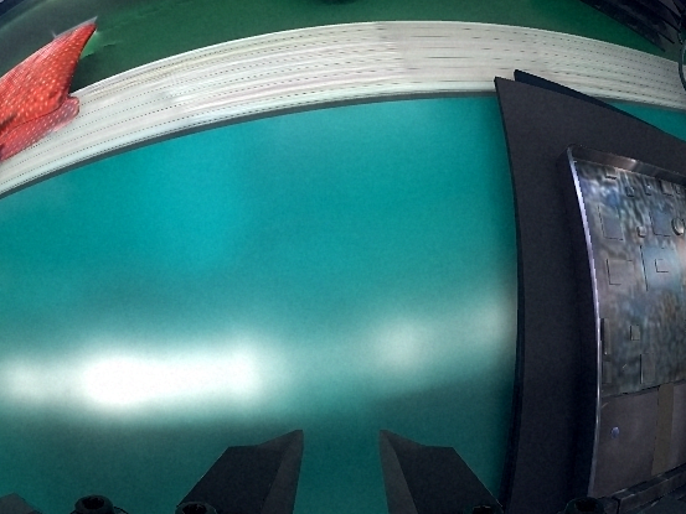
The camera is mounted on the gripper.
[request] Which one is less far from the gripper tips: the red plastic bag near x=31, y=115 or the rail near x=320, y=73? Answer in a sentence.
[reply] The rail — that one's closer.
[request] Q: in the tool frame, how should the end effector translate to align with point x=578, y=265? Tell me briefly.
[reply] 121 mm right and 55 mm up.
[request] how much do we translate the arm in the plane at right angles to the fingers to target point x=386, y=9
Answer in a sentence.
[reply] Jog 43 mm right and 313 mm up.
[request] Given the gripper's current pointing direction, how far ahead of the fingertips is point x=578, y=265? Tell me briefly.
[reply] 49 mm along the approach axis.
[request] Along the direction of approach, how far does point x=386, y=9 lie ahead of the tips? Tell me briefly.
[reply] 144 mm in the pointing direction.
